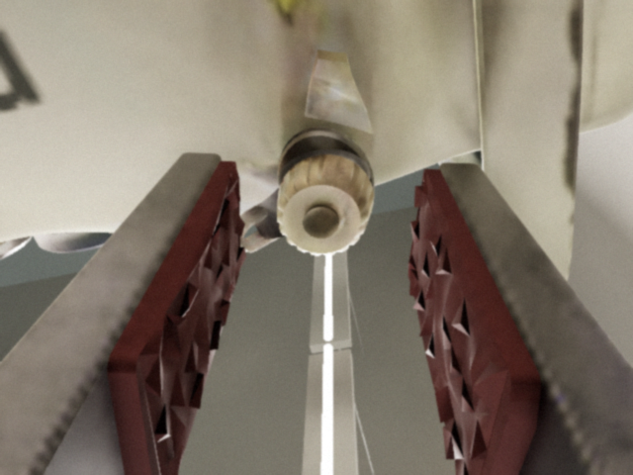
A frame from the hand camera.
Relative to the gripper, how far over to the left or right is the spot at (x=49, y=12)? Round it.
Left by 4 cm
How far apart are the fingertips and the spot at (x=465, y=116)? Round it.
4 cm
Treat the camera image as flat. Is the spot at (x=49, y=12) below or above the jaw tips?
Above
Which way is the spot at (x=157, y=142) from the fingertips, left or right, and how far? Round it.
Left by 3 cm
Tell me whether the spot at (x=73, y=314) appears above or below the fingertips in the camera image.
Below
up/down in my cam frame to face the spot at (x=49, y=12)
Up
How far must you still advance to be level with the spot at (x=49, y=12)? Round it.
2 cm
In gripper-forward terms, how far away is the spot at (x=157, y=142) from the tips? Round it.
3 cm
